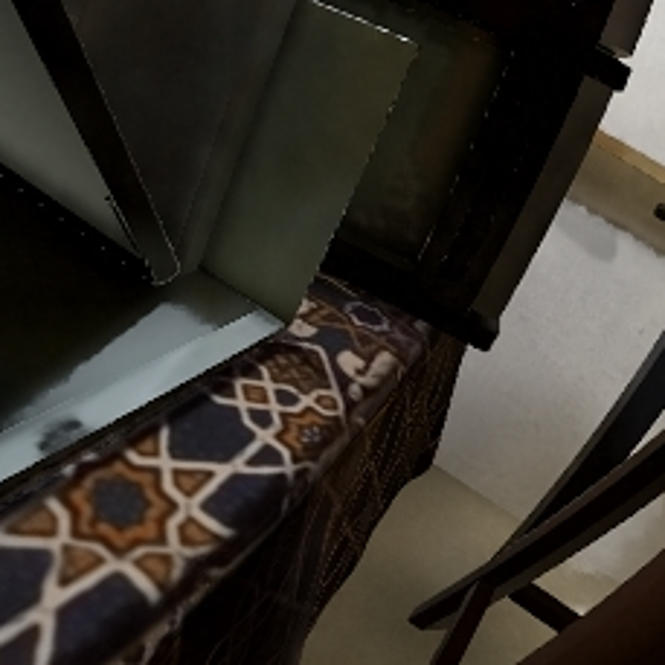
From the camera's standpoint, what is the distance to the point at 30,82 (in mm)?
187

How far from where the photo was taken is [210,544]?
0.597 ft

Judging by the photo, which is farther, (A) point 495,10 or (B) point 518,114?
(B) point 518,114

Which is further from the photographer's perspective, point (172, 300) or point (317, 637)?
point (317, 637)

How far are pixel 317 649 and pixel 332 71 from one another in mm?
594

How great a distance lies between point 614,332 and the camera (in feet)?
2.780

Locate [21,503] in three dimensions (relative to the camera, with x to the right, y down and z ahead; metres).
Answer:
(-0.087, 0.051, 0.162)

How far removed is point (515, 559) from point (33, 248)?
0.535 m

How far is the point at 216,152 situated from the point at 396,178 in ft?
0.451

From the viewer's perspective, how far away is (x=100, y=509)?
17.4 cm

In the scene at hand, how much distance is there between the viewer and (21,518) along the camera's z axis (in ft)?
0.517

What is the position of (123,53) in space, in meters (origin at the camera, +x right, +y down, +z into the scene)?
(-0.098, -0.136, 0.275)

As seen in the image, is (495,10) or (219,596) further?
(495,10)

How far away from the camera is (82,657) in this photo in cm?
13.3

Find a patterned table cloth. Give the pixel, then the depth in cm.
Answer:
[175, 567], 16.9 cm

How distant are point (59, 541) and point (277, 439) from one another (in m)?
0.097

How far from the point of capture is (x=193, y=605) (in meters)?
0.164

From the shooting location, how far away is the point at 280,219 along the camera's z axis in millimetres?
293
